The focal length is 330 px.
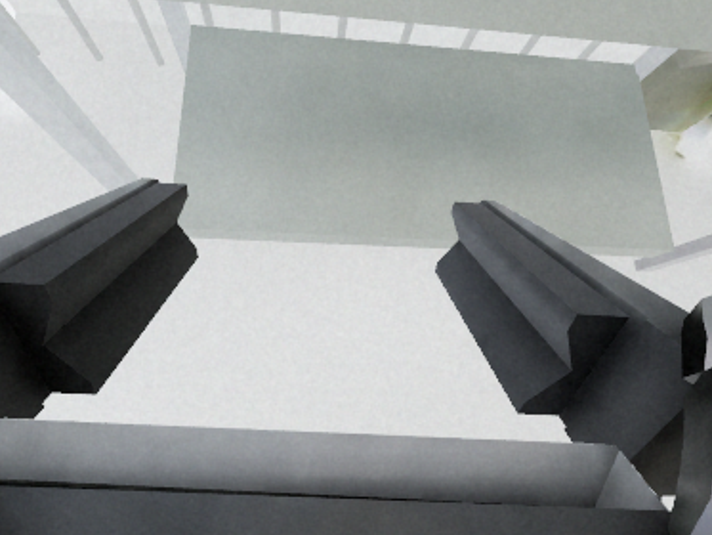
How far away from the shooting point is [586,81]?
94.0cm

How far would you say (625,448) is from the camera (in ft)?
0.15

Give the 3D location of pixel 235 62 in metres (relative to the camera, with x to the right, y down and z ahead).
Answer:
(-0.282, -0.456, 0.781)

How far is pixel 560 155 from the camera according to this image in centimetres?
85.5

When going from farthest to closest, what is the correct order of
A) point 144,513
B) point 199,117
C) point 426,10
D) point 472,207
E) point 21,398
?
1. point 199,117
2. point 426,10
3. point 472,207
4. point 21,398
5. point 144,513

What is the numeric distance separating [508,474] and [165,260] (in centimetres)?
8.3

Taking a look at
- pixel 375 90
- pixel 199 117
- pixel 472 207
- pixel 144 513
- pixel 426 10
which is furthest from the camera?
pixel 375 90

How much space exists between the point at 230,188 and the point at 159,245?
66.1cm

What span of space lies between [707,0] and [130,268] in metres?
0.43

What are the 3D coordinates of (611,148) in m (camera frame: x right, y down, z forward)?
(0.592, -0.269, 0.888)

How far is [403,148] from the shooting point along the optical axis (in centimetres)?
78.8

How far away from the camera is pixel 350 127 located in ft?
2.56

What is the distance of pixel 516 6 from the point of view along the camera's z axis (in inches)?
11.58

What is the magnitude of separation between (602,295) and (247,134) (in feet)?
2.57

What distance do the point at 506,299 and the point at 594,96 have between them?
109.1 centimetres

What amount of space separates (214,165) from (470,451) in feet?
2.53

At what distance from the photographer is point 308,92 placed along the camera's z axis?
0.79 metres

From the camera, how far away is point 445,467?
0.081ft

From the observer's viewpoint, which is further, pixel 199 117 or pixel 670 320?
pixel 199 117

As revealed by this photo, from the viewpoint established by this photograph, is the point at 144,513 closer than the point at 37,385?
Yes

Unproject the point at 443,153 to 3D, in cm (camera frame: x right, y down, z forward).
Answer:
(18.7, -24.6, 80.1)

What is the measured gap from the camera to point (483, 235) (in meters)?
0.08

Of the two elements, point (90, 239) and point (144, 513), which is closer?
point (144, 513)
